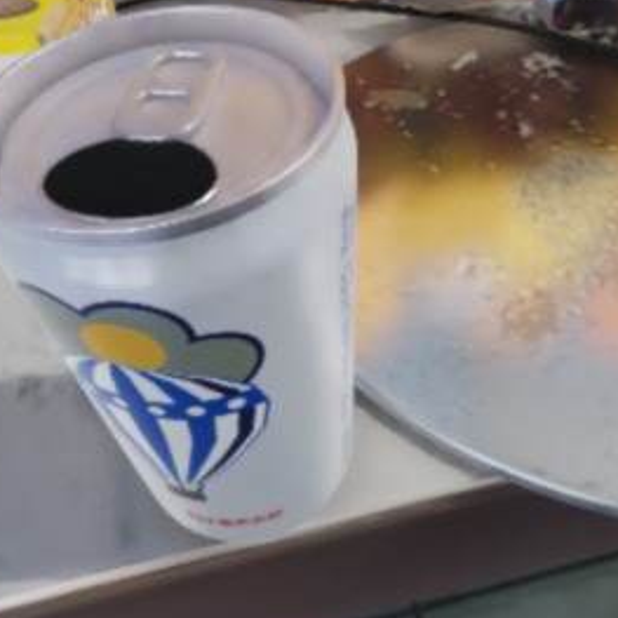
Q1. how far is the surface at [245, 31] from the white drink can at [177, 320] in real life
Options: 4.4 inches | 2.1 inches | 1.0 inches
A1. 2.1 inches

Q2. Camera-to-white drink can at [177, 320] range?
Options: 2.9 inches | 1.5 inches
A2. 2.9 inches

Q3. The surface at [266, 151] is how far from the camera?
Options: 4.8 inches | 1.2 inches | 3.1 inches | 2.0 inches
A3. 3.1 inches

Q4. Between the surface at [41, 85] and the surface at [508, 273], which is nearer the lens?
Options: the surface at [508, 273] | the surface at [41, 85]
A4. the surface at [41, 85]

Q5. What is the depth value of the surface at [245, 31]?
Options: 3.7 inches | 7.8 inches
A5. 3.7 inches

